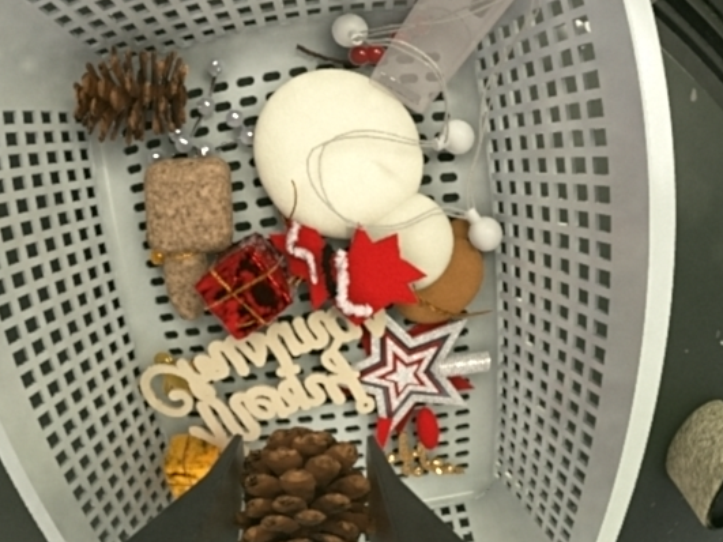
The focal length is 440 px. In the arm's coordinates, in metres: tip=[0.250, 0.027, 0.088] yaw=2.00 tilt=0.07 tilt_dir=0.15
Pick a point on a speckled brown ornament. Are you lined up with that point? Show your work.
Speckled brown ornament: pixel (170, 192)
Where the gripper would land: (316, 354)
Gap right in the picture ≈ -0.067 m
Gap up in the picture ≈ 0.091 m
Picture right, in the arm's axes = (cos(yaw), sin(yaw)) = (cos(2.00), sin(2.00)) = (-0.416, 0.909)
Picture up, in the arm's axes = (-sin(yaw), cos(yaw)) = (-0.909, -0.416)
Move = gap right × picture right + gap up × picture up = -0.067 × (-0.416, 0.909) + 0.091 × (-0.909, -0.416) = (-0.055, -0.099) m
Goal = tip + move = (0.250, 0.027) + (-0.055, -0.099) = (0.195, -0.072) m
Length of the move = √((-0.055)² + (-0.099)²) = 0.113 m
Lined up (within 0.02 m)? 0.113 ≥ 0.02, so no
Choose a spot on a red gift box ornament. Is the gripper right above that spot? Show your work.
Red gift box ornament: pixel (237, 293)
Where the gripper would land: (316, 354)
Gap right in the picture ≈ -0.032 m
Gap up in the picture ≈ 0.047 m
Picture right, in the arm's axes = (cos(yaw), sin(yaw)) = (cos(2.00), sin(2.00)) = (-0.416, 0.909)
Picture up, in the arm's axes = (-sin(yaw), cos(yaw)) = (-0.909, -0.416)
Move = gap right × picture right + gap up × picture up = -0.032 × (-0.416, 0.909) + 0.047 × (-0.909, -0.416) = (-0.029, -0.049) m
Goal = tip + move = (0.250, 0.027) + (-0.029, -0.049) = (0.221, -0.022) m
Length of the move = √((-0.029)² + (-0.049)²) = 0.057 m
Lined up (within 0.02 m)? 0.057 ≥ 0.02, so no
